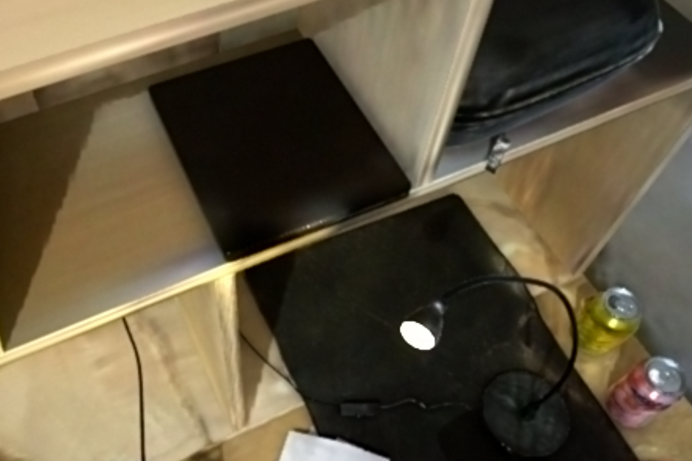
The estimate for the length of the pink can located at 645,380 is 12.3 centimetres.
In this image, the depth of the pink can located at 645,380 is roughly 91.4 centimetres.
